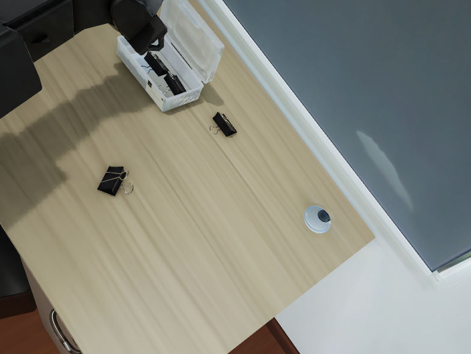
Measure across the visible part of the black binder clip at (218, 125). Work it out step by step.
True size: about 5.0 cm
Opposite edges: (213, 117), (227, 136)
Size in the image = sqrt((227 - 213)^2 + (136 - 117)^2) = 24 px
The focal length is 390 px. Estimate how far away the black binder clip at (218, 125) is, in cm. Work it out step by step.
Depth = focal length * true size / size in the image = 390 * 5.0 / 24 = 81.2 cm
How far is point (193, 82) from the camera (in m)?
0.81
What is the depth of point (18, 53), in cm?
45.2
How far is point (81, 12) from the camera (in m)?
0.55
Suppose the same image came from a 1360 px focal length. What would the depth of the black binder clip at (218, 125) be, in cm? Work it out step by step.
Depth = focal length * true size / size in the image = 1360 * 5.0 / 24 = 283.3 cm
